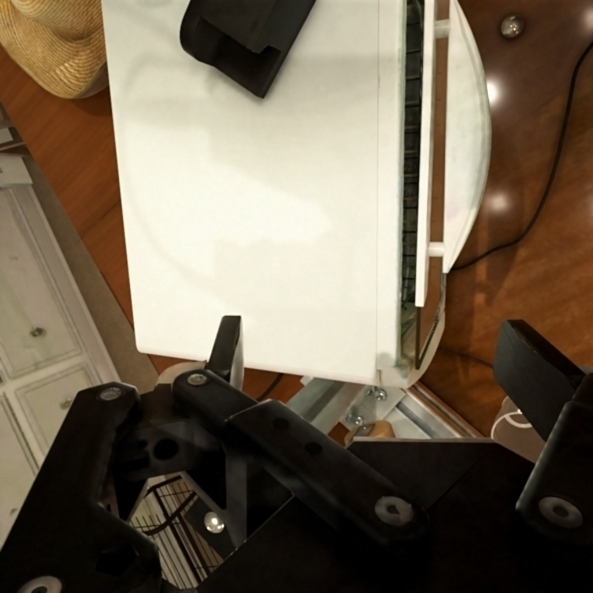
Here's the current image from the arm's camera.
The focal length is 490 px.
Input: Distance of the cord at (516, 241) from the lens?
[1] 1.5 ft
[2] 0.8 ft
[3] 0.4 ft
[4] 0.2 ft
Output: 1
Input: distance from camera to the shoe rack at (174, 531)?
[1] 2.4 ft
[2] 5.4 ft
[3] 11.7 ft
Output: 2
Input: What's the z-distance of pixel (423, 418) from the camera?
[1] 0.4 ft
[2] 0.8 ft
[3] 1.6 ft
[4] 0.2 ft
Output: 3
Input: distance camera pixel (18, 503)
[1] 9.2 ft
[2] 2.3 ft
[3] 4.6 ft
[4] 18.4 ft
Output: 3
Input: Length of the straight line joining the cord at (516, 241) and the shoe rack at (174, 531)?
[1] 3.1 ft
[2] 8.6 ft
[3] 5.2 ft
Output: 3
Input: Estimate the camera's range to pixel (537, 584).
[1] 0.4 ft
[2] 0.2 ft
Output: 2
